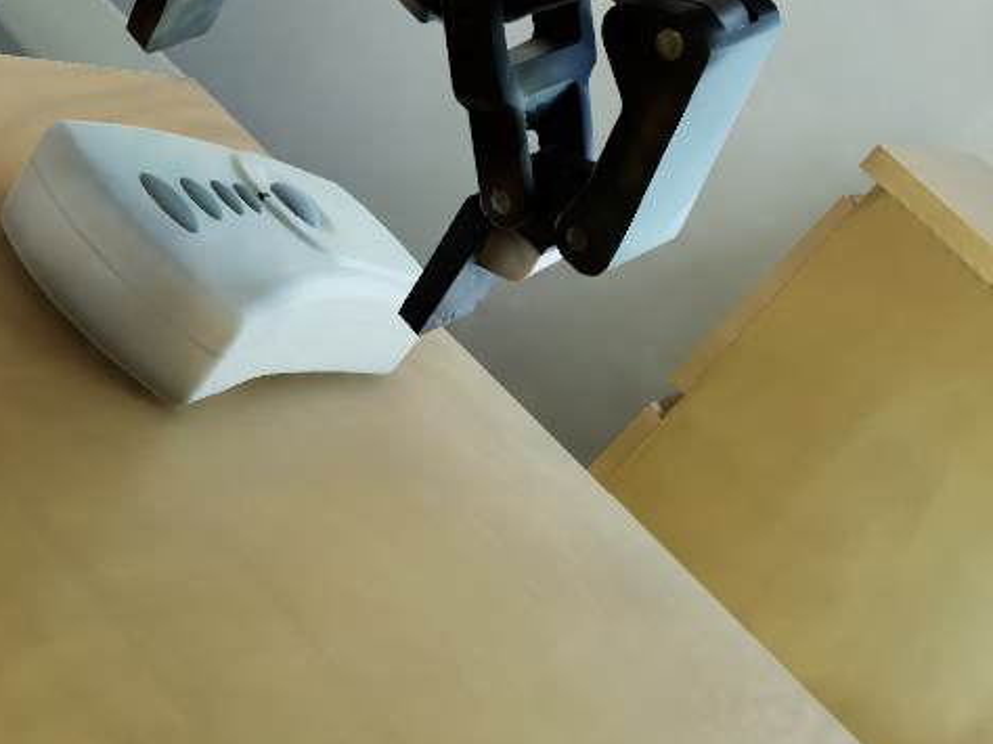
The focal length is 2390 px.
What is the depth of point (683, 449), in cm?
189.0
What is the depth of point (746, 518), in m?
1.876
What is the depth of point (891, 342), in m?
1.829
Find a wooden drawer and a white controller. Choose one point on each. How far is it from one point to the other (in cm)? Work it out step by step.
Wooden drawer: at (707, 351), depth ≈ 188.0 cm
White controller: at (141, 260), depth ≈ 47.7 cm
Difference across the image ≈ 33.9 cm
Depth difference = 188.0 - 47.7 = 140.3 cm
Straight-line distance = sqrt(difference across the image^2 + depth difference^2) = sqrt(33.9^2 + 140.3^2) = 144.3 cm
